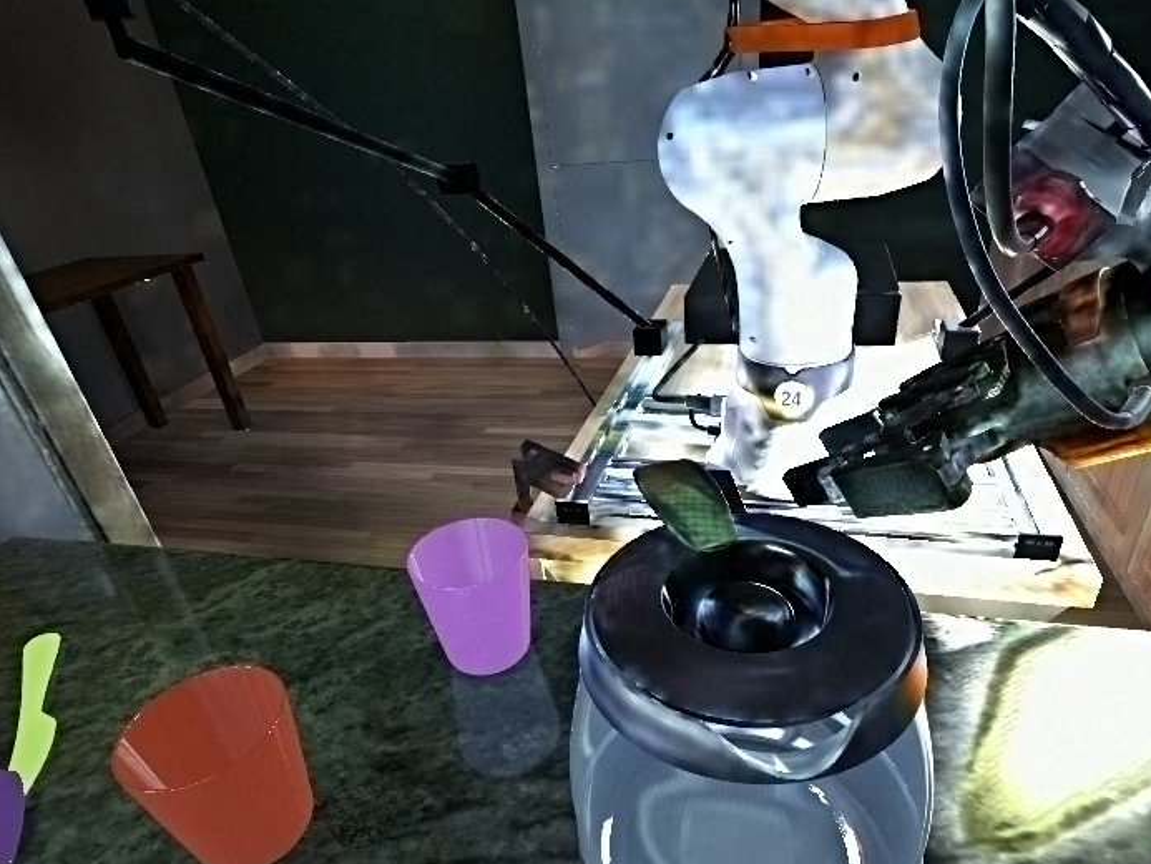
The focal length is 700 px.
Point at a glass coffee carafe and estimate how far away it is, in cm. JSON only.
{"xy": [758, 858], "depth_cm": 23.0}
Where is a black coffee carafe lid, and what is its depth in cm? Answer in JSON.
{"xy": [769, 610], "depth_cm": 25.9}
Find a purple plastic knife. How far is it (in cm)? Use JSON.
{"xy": [9, 821], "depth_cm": 38.9}
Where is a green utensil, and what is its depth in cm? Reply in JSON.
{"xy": [35, 738], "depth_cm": 44.5}
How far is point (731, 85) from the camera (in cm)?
56.1
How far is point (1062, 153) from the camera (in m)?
0.22
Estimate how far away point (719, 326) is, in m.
1.24
